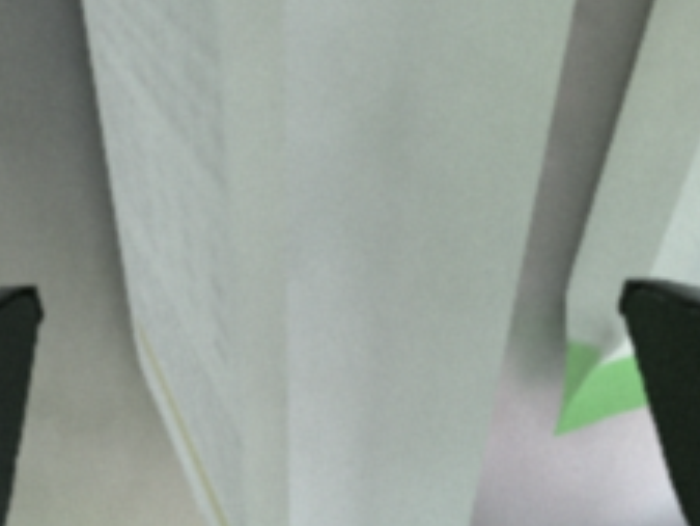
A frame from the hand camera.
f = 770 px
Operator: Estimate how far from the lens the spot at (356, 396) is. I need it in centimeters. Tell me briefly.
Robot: The distance between the lens and the spot at (356, 396) is 10.8 cm.
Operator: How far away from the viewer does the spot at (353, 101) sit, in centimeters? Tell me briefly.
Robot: Relative to the camera, the spot at (353, 101) sits at a depth of 8.4 cm.
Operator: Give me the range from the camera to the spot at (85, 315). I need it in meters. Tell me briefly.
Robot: From the viewpoint of this photo, the spot at (85, 315) is 0.215 m away.
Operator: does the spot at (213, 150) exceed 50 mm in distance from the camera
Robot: yes
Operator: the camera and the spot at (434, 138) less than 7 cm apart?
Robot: no
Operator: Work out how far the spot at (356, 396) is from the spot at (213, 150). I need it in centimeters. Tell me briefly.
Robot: The Euclidean distance from the spot at (356, 396) to the spot at (213, 150) measures 3.9 cm.
